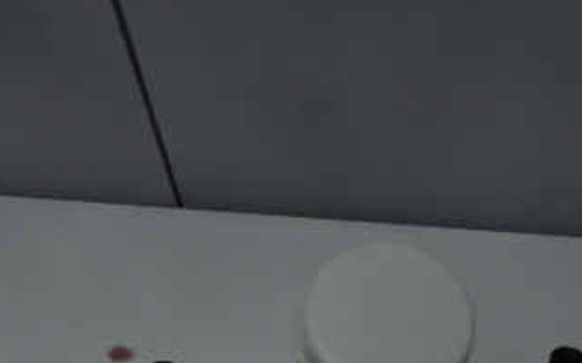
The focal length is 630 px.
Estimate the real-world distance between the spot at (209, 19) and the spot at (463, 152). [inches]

about 6.2 inches

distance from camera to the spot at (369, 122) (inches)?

about 13.6 inches

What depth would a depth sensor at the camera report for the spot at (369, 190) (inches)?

about 15.5 inches

